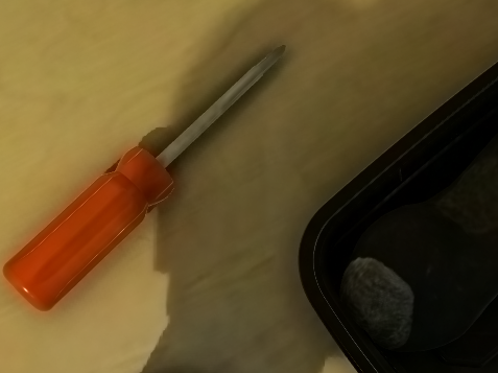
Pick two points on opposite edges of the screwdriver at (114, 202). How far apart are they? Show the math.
Real size ≈ 18.0 cm
Edge pixels: (20, 294), (277, 47)
Apparent size = √((277 − 20)² + (294 − 47)²) = 356 px
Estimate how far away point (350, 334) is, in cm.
23.8
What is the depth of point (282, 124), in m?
0.296
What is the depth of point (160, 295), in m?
0.280
